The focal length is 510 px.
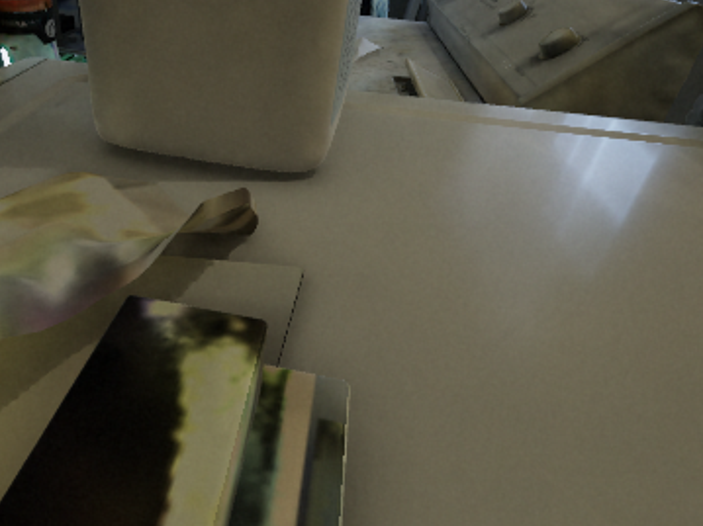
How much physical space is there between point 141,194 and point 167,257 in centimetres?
6.6

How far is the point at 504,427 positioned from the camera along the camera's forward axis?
195 millimetres

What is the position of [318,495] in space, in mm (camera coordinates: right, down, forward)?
(-9, 58, 130)

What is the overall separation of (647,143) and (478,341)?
0.32 meters

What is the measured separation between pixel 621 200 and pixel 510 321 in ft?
0.55

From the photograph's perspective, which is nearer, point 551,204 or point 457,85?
point 551,204

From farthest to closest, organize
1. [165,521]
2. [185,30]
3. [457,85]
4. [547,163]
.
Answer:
[457,85] > [547,163] > [185,30] > [165,521]

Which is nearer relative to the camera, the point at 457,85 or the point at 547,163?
the point at 547,163

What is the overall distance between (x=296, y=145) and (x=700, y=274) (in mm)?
222

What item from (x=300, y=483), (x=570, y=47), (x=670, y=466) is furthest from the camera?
(x=570, y=47)

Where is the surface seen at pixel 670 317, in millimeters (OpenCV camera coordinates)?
(141, 24, 266)

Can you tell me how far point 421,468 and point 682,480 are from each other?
0.09m

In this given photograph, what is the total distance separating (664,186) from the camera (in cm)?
39.0

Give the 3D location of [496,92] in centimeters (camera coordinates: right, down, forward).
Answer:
(18.2, -22.5, 71.3)

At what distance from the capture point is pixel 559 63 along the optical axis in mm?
621

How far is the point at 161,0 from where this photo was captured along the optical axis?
25.6 centimetres

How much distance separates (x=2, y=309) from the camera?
13.3cm

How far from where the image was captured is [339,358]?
0.21 m

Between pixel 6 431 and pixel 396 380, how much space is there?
135 millimetres

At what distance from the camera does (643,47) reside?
57.0 centimetres

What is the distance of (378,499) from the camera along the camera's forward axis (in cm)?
16.3

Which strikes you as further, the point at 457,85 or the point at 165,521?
the point at 457,85

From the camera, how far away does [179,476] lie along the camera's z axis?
0.320 feet
